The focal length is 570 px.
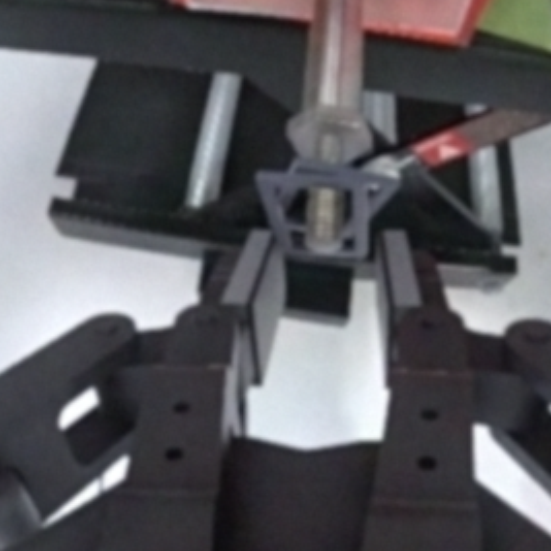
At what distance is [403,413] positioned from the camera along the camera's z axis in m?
0.076

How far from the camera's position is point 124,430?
0.358 feet

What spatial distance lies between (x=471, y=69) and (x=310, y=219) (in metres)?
0.143

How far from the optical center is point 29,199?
1.524ft

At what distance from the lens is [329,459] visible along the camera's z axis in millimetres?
78

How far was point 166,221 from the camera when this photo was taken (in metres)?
0.420

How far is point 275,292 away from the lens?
0.140 metres

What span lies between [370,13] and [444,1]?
2.5 cm

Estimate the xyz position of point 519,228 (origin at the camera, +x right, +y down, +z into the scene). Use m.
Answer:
(0.215, -0.036, 0.475)

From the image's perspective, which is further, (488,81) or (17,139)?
(17,139)

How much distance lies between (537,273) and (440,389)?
440mm

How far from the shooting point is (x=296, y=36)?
0.685 feet

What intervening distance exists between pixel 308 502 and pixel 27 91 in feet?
1.743

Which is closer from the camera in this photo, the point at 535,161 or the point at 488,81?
the point at 488,81

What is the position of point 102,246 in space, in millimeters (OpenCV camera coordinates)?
(-142, -19, 456)

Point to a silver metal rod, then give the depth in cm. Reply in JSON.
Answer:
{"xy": [314, 135], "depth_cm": 11.7}

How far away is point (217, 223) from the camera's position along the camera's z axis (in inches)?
16.62
